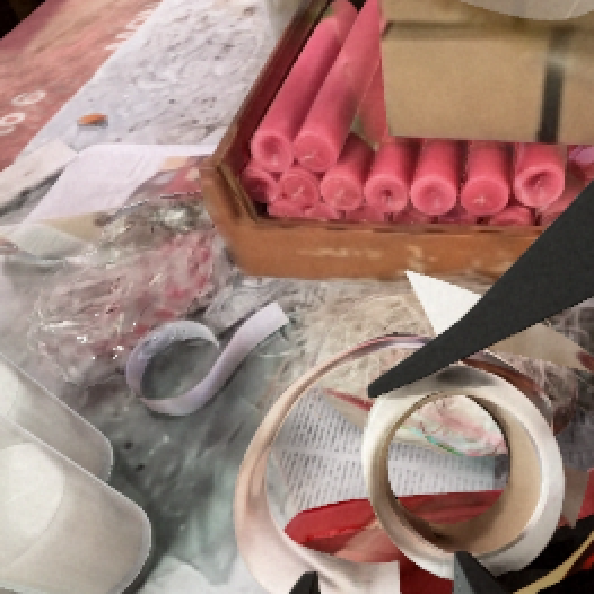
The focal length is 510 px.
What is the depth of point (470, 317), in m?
0.109
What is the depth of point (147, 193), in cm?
56.8
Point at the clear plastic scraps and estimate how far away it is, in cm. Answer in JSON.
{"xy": [118, 301], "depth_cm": 44.8}
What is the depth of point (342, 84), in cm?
40.7
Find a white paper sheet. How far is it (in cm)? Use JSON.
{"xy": [84, 202], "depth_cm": 59.2}
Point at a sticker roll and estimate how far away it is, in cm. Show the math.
Location: (531, 457)
Endpoints: (379, 521), (553, 427)
Size in pixels = √((553 - 379)² + (521 - 427)²) = 198 px
Physical size ≈ 5.1 cm
Distance from the camera = focal length × physical size / size in pixels = 510 × 5.1 / 198 = 13.1 cm
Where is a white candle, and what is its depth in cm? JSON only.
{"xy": [53, 511], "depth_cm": 26.8}
